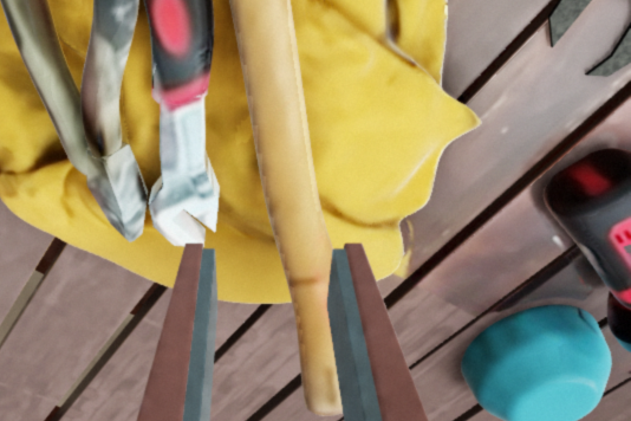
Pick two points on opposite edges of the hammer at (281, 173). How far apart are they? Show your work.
True size ≈ 2.2 cm
Edges: (261, 177), (314, 168)
Apparent size = √((314 - 261)² + (177 - 168)²) = 54 px
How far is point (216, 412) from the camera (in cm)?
47.2
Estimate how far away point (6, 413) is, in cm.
47.2
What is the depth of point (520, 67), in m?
0.298
